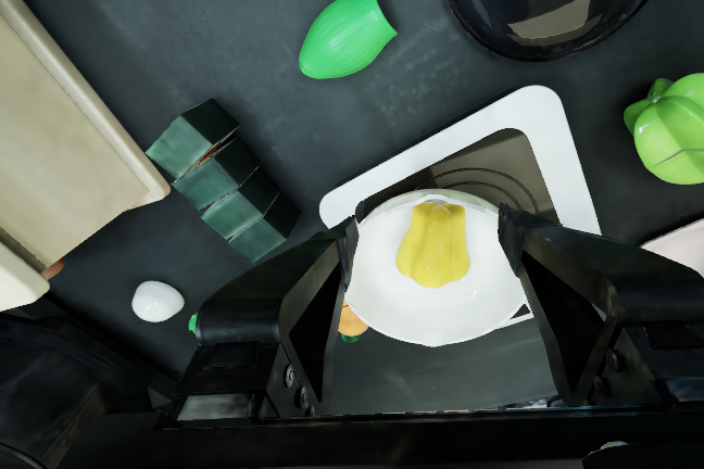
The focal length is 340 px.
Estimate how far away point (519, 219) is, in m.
0.13
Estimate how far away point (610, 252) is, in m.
0.09
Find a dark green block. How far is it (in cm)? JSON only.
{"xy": [200, 185], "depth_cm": 20.5}
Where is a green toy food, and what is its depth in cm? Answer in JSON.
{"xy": [664, 127], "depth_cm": 17.9}
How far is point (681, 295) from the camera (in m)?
0.07
